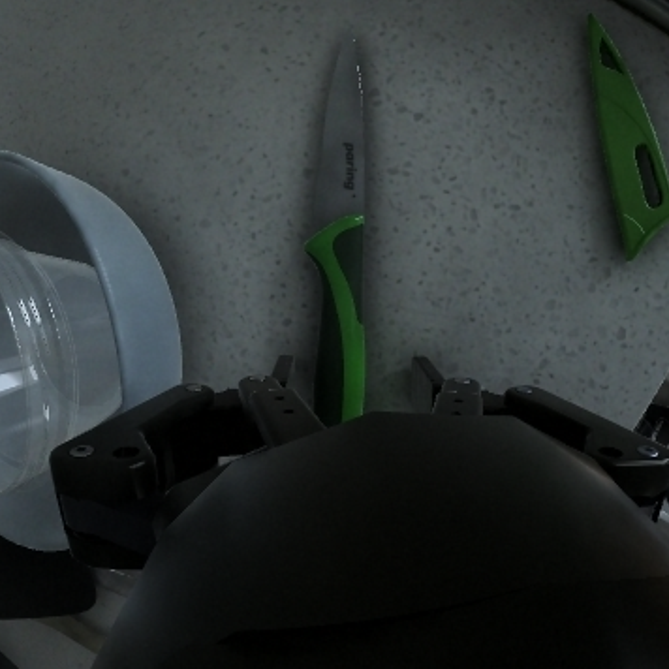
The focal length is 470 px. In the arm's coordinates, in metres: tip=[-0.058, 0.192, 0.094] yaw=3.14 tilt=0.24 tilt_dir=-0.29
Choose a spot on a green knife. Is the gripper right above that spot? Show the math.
Green knife: at (337, 198)
Going straight down, the gripper lands at: (354, 376)
Offset right in the picture ≈ -0.006 m
Offset up in the picture ≈ 0.072 m
Picture right, in the arm's axes = (cos(yaw), sin(yaw)) = (cos(3.14), sin(3.14)) = (-1.000, 0.002)
Picture up, in the arm's axes = (-sin(yaw), cos(yaw)) = (-0.002, -1.000)
Move = offset right · picture right + offset up · picture up = -0.006 · (-1.000, 0.002) + 0.072 · (-0.002, -1.000) = (0.006, -0.072) m
Target = tip + move = (-0.058, 0.192) + (0.006, -0.072) = (-0.052, 0.120) m
Distance to move = √(0.006² + (-0.072)²) = 0.072 m
Lined up (within 0.02 m)? 0.072 ≥ 0.02, so no
